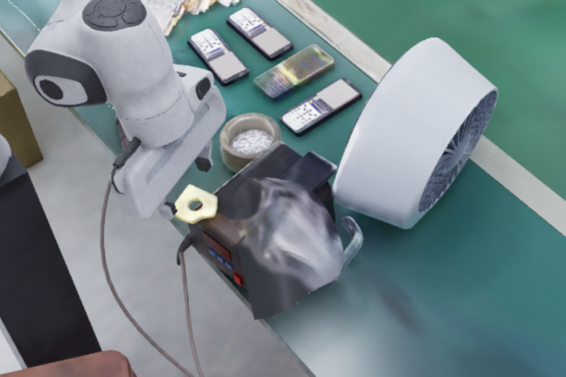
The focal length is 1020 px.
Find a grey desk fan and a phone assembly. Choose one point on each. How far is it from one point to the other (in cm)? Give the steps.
Grey desk fan: at (401, 125), depth ≈ 126.0 cm
Phone assembly: at (314, 110), depth ≈ 155.7 cm
Difference in the image plane ≈ 9.2 cm
Depth difference = 155.7 − 126.0 = 29.7 cm
Straight-line distance = √(difference in the image plane² + depth difference²) = √(9.2² + 29.7²) = 31.1 cm
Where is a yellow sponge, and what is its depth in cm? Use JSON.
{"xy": [209, 201], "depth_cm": 134.5}
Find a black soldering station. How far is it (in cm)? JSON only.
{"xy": [218, 230], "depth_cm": 132.4}
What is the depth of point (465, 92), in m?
1.27
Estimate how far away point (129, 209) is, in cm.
123.2
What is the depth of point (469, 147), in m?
1.39
